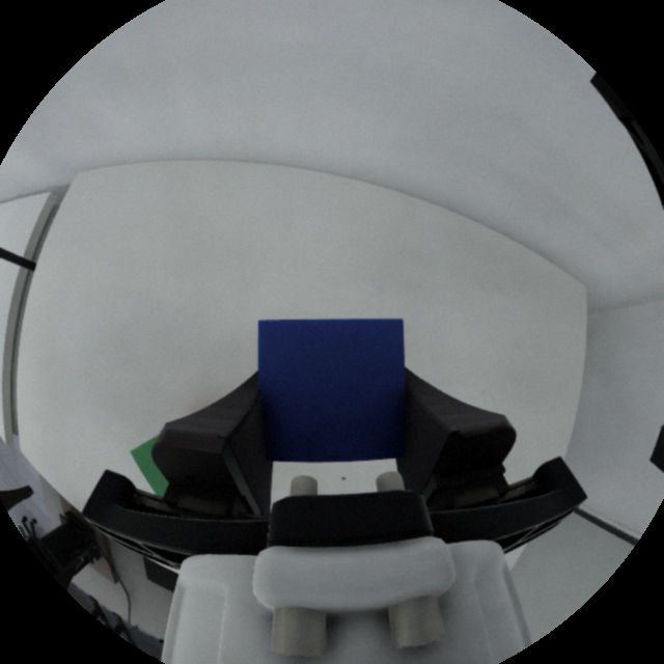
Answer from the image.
Roughly how far is the point at <299, 299> from the blue cube at <324, 364> in the actual scene?
A. 182 mm B. 40 mm C. 85 mm
A
Given 460 mm, is the point at <151, 399> nearer the camera than that?
A. Yes B. No
A
Determine whether the point at <352, 106> is located at a distance greater than 400 mm from the camera.
A. Yes B. No
B
How far from the camera would you say the blue cube at <324, 364> is?
A. 84 mm B. 166 mm
A
Distance, the point at <151, 399> to the point at <210, 134>?
A. 520 mm B. 201 mm C. 323 mm
C
